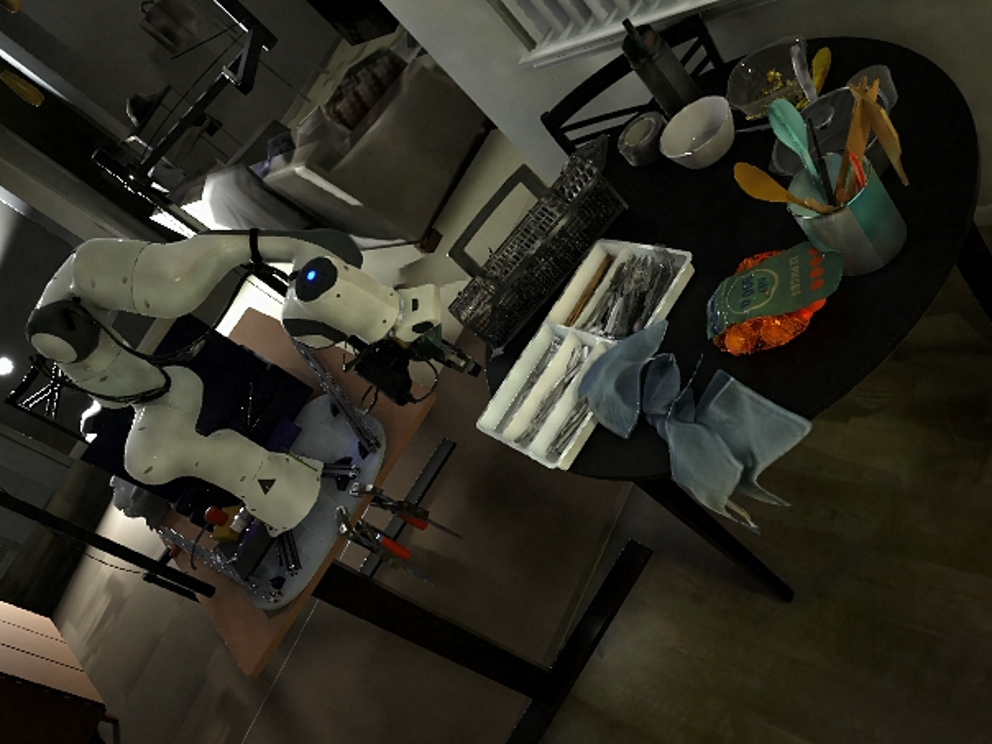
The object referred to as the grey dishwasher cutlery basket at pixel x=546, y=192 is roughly 1.5 feet long.
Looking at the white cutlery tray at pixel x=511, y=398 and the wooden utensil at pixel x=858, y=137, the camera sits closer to the wooden utensil.
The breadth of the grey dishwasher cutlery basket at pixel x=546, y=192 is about 0.8 feet.
